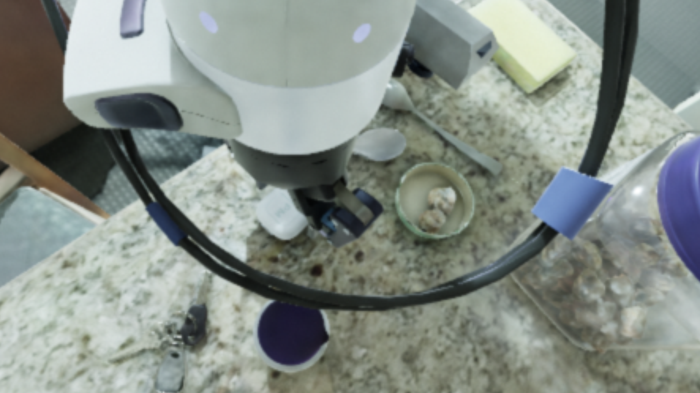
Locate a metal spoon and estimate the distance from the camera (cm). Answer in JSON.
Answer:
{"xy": [398, 101], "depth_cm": 41.3}

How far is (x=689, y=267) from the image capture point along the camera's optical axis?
0.227 m

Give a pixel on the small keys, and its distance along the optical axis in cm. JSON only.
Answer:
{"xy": [155, 338], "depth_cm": 30.1}

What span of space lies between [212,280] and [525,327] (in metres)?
0.283

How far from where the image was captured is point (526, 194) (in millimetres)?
406

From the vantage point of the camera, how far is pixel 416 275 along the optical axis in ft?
1.172

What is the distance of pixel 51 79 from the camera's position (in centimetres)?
107.1

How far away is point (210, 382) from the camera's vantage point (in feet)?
0.981

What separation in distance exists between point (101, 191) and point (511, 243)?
1.361 m

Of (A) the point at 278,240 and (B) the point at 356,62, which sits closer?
(B) the point at 356,62

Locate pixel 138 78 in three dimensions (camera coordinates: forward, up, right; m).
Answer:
(0.135, 0.041, -0.074)

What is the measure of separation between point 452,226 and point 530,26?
25.8 centimetres

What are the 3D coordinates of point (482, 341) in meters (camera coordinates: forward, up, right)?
(0.344, -0.130, 0.116)

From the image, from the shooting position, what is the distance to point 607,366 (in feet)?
1.158

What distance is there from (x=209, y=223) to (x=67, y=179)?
1.272 m

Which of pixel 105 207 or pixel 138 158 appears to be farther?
pixel 105 207

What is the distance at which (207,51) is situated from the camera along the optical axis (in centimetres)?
11.8

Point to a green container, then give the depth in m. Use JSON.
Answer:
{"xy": [424, 179], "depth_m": 0.392}

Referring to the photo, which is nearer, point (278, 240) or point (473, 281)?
point (473, 281)

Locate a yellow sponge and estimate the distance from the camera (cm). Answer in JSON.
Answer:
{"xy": [538, 54], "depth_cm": 44.8}

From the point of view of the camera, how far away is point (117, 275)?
318 mm
